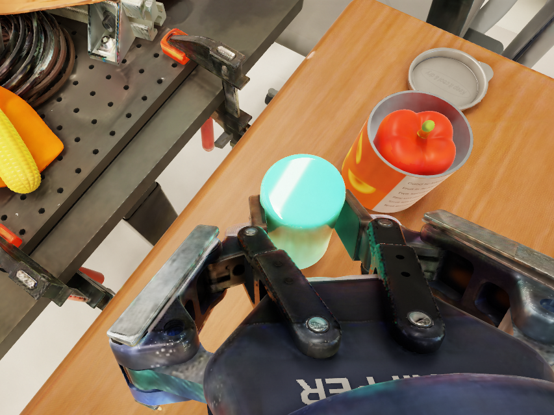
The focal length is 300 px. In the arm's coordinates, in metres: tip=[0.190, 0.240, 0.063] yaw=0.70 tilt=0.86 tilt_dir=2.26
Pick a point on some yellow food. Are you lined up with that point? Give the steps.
Yellow food: at (19, 166)
Where the gripper would land if it went straight down: (283, 241)
Offset right in the image ≈ -0.222 m
Offset up in the image ≈ 0.082 m
Image right, in the arm's axes = (cos(yaw), sin(yaw)) = (cos(0.70), sin(0.70)) = (0.765, 0.644)
Image up, in the arm's axes = (-sin(yaw), cos(yaw)) = (-0.644, 0.765)
Move = offset right × image right + offset up × image up = -0.222 × (0.765, 0.644) + 0.082 × (-0.644, 0.765) = (-0.223, -0.080) m
Goal = tip + move = (0.190, 0.240) + (-0.223, -0.080) = (-0.033, 0.160) m
Length of the move = √((-0.223)² + (-0.080)²) = 0.237 m
Lined up (within 0.02 m)? 0.237 ≥ 0.02, so no
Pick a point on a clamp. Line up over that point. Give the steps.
Clamp: at (228, 64)
Where the gripper would land if it went straight down: (283, 241)
Offset right in the image ≈ -0.035 m
Offset up in the image ≈ 0.176 m
Image right, in the arm's axes = (cos(yaw), sin(yaw)) = (cos(0.70), sin(0.70)) = (0.765, 0.644)
Image up, in the arm's axes = (-sin(yaw), cos(yaw)) = (-0.644, 0.765)
Move = offset right × image right + offset up × image up = -0.035 × (0.765, 0.644) + 0.176 × (-0.644, 0.765) = (-0.140, 0.112) m
Goal = tip + move = (0.190, 0.240) + (-0.140, 0.112) = (0.050, 0.352) m
Length of the move = √((-0.140)² + 0.112²) = 0.179 m
Lined up to begin with (within 0.02 m)? 0.179 ≥ 0.02, so no
